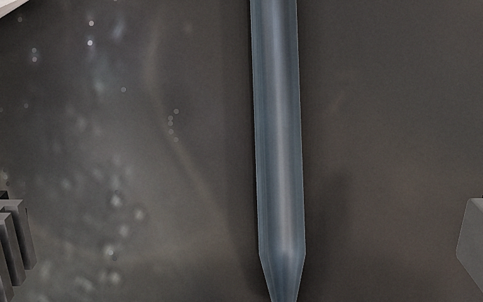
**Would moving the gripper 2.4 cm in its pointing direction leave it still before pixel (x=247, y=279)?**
yes

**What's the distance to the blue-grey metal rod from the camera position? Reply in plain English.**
Looking through the camera, the blue-grey metal rod is about 13.4 cm away.

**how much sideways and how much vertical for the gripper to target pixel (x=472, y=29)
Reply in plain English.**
The lateral and vertical move bringing the gripper in line with pixel (x=472, y=29) is 7.2 cm right and 2.1 cm up.

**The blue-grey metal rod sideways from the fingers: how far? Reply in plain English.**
To line the gripper up with the blue-grey metal rod, it needs to move 1.1 cm right.

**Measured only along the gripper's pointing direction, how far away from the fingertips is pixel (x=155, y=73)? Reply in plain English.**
The forward distance from the fingertips along the gripper's axis to pixel (x=155, y=73) is 9.3 cm.

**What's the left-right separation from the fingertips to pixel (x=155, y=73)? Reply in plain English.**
Seen from the wrist camera, pixel (x=155, y=73) is offset from the fingertips by 3.1 cm left.

